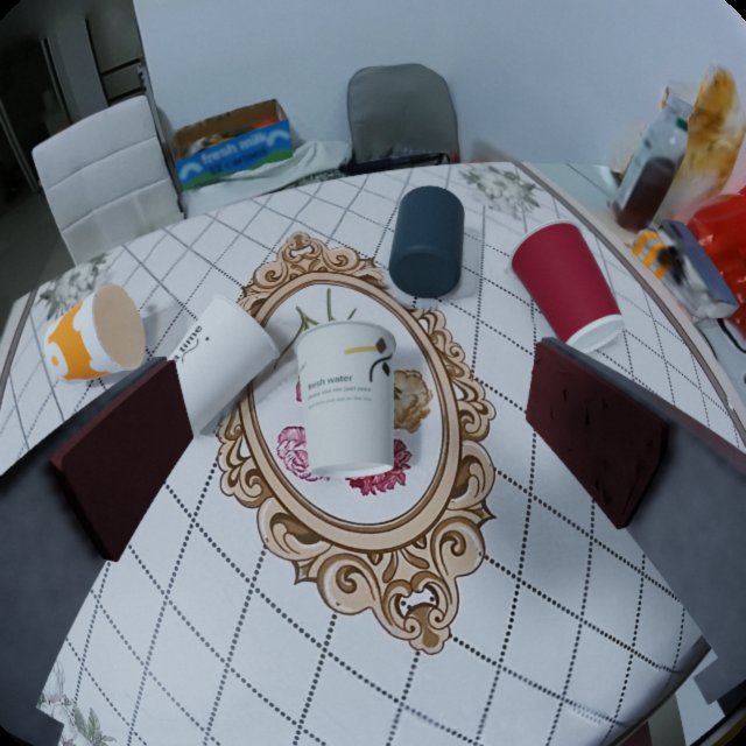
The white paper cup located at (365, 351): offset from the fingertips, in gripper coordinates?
In the tool frame, the offset from the fingertips to the white paper cup located at (365, 351) is 0.8 centimeters right, 3.4 centimeters down and 13.4 centimeters forward.

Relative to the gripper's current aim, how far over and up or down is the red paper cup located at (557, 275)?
Needs 17.7 centimeters right and 1.3 centimeters up to point at the red paper cup located at (557, 275).

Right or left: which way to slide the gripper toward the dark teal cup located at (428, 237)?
Should be right.

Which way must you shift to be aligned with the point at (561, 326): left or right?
Easy: right.

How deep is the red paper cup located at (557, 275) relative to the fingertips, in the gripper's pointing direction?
Around 19.7 centimeters forward.

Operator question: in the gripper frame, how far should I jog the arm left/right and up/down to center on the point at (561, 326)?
The in-plane displacement from the gripper axis to the point at (561, 326) amounts to 18.0 centimeters right and 3.0 centimeters down.

